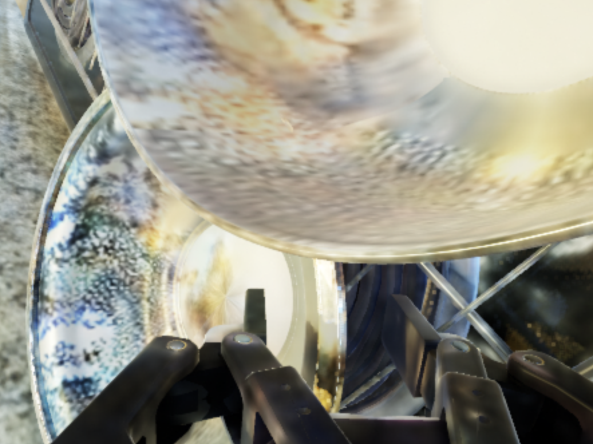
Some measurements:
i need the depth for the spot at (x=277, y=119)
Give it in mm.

155

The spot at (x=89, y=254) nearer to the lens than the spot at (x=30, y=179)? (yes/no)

yes

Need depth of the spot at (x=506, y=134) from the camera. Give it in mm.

156

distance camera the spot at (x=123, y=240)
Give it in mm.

294

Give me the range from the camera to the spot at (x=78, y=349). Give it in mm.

272

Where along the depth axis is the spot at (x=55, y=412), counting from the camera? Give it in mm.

248

